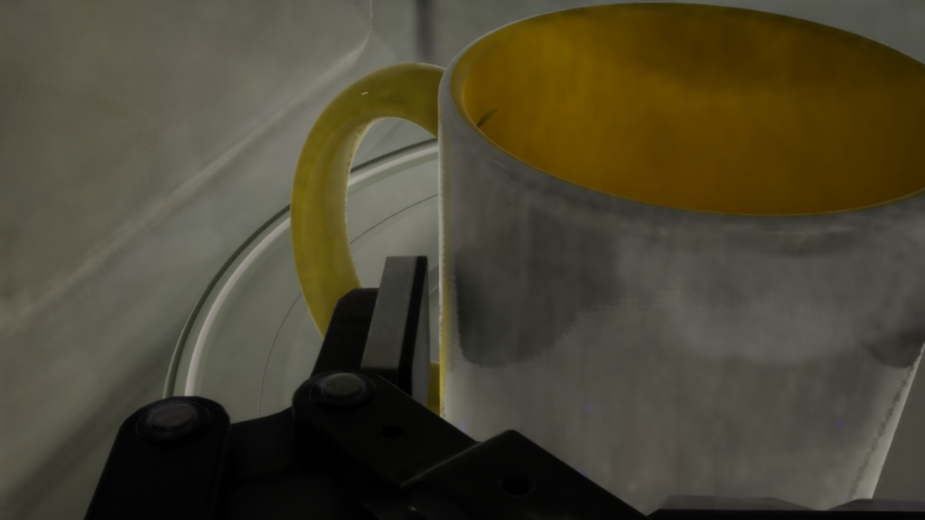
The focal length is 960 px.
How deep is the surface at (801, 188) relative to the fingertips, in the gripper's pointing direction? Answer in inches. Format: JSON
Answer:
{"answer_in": 0.9}
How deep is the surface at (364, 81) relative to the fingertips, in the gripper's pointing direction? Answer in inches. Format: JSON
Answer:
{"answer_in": 0.7}
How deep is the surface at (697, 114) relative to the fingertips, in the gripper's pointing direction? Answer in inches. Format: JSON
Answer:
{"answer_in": 1.3}
